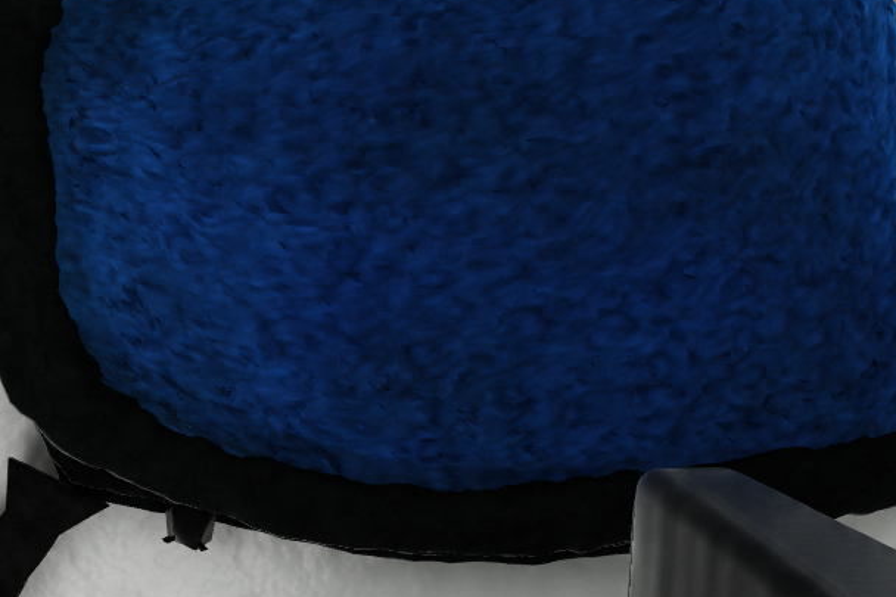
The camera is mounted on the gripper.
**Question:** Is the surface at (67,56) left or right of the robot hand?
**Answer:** Going by the photo, left.

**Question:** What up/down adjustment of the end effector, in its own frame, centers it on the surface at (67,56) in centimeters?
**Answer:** Roughly 2.5 cm up.

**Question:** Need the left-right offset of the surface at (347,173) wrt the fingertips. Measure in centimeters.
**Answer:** 0.4 cm to the right or so.

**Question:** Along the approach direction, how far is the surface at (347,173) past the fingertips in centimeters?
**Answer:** Close to 7.3 cm.

